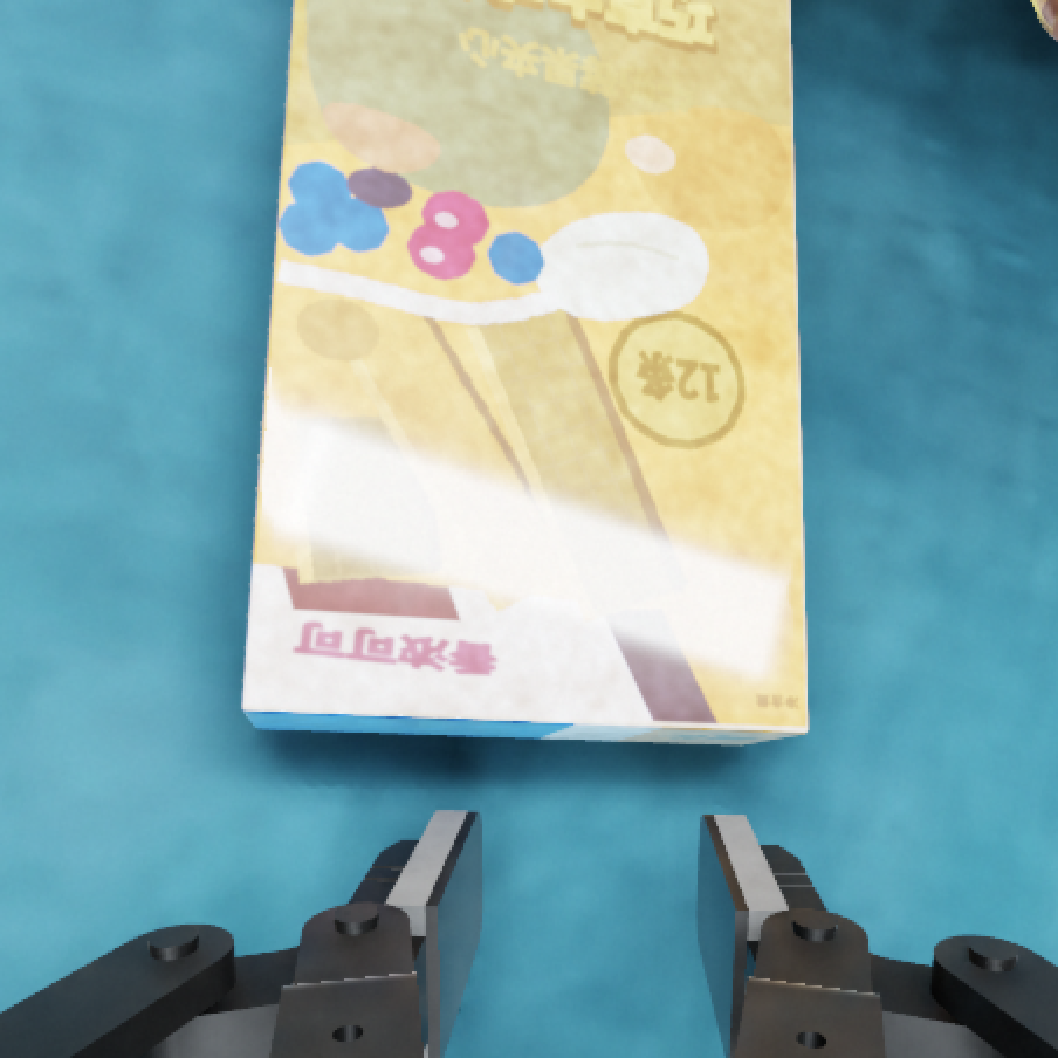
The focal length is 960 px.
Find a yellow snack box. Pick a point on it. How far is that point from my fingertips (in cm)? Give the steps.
Where the fingertips would meet: pixel (589, 885), depth ≈ 15.0 cm
Yellow snack box: pixel (452, 253), depth ≈ 15.3 cm
Ahead = object depth − fingertip depth = 15.3 − 15.0 = 0.3 cm
Right of the fingertips ≈ -2.2 cm
Down from the fingertips ≈ -10.0 cm
Straight-line distance = √(ahead² + right² + down²) = √(0.3² + (-2.2)² + (-10.0)²) = 10.2 cm
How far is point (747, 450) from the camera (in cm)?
16.2
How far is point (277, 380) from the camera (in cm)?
14.2
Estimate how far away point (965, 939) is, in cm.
10.9
